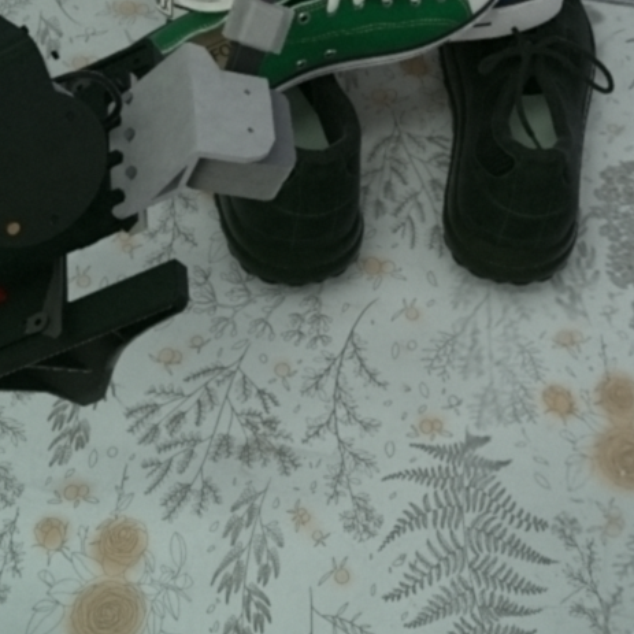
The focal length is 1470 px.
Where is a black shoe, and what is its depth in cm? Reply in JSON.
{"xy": [501, 108], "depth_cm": 91.0}
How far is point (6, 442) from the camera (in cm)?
83.6
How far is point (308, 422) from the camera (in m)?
0.87
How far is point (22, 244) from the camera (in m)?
0.50
